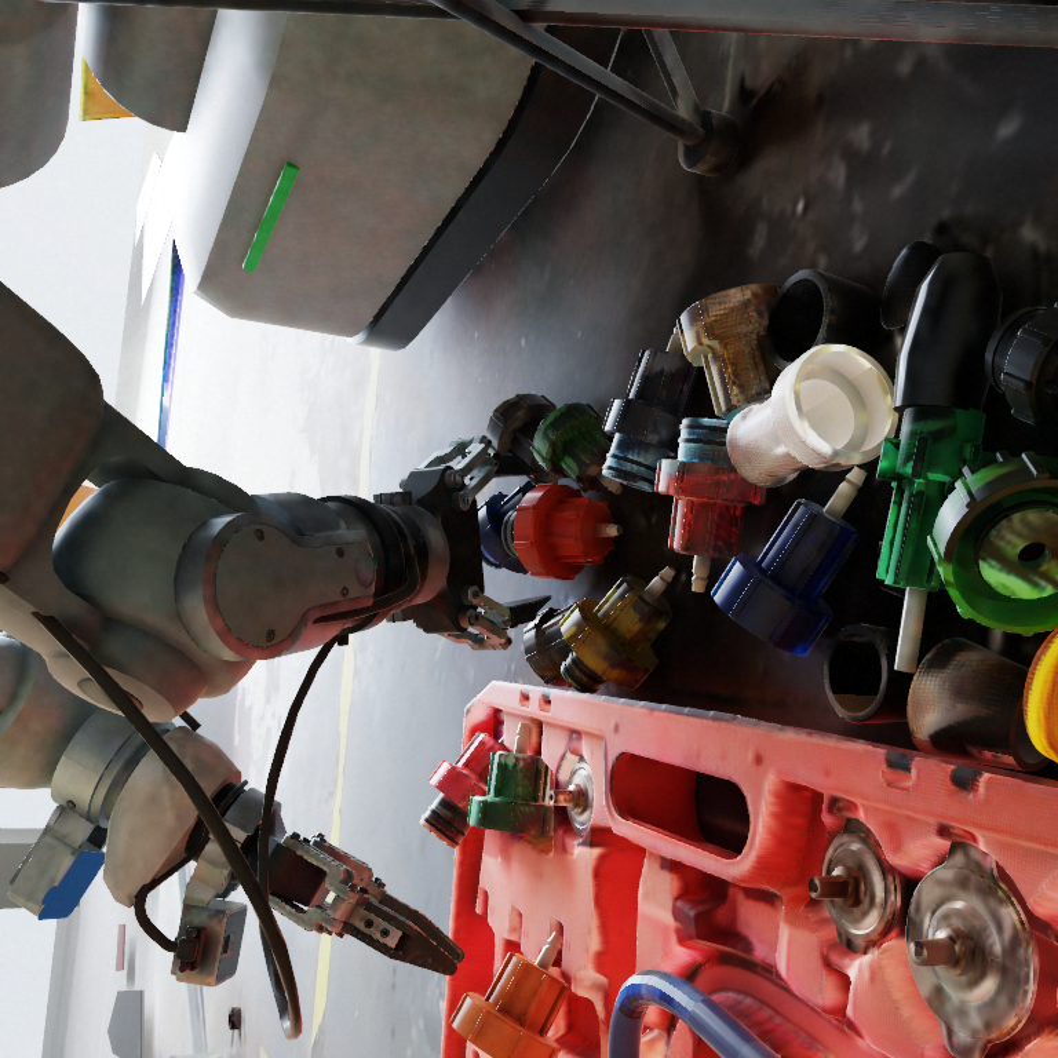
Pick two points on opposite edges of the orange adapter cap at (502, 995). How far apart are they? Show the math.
Physical span ~ 5.8 cm
Edges: (463, 995), (567, 995)
Span in pixels = 567 - 463 = 104 px
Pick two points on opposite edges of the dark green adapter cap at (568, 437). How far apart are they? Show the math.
Physical span ~ 5.5 cm
Edges: (560, 406), (582, 490)
Span in pixels = sqrt((582 - 560)**2 + (490 - 406)**2) = 87 px
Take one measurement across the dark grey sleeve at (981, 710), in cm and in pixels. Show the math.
Physical span ~ 4.0 cm
Edges: (974, 763), (991, 651)
Span in pixels = sqrt((991 - 974)**2 + (763 - 651)**2) = 113 px
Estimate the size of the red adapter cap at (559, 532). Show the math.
Physical span ~ 6.0 cm
Edges: (525, 567), (592, 500)
Span in pixels = sqrt((592 - 525)**2 + (567 - 500)**2) = 95 px
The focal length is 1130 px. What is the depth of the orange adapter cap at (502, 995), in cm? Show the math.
Distance = focal length * physical span / span in pixels = 1130 * 5.8 / 104 = 63.0 cm
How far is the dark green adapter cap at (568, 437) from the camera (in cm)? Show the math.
Distance = focal length * physical span / span in pixels = 1130 * 5.5 / 87 = 71.4 cm
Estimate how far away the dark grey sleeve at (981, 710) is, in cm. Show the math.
Distance = focal length * physical span / span in pixels = 1130 * 4.0 / 113 = 40.0 cm
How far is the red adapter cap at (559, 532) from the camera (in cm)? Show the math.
Distance = focal length * physical span / span in pixels = 1130 * 6.0 / 95 = 71.4 cm
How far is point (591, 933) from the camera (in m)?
0.610
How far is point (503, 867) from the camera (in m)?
0.725
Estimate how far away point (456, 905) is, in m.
0.772
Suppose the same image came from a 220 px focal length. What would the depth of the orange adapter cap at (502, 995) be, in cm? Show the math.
Distance = focal length * physical span / span in pixels = 220 * 5.8 / 104 = 12.3 cm
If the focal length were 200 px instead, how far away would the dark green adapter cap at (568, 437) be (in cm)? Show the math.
Distance = focal length * physical span / span in pixels = 200 * 5.5 / 87 = 12.6 cm
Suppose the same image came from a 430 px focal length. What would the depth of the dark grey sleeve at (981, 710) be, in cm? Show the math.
Distance = focal length * physical span / span in pixels = 430 * 4.0 / 113 = 15.2 cm
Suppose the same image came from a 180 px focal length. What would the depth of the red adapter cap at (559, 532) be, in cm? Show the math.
Distance = focal length * physical span / span in pixels = 180 * 6.0 / 95 = 11.4 cm
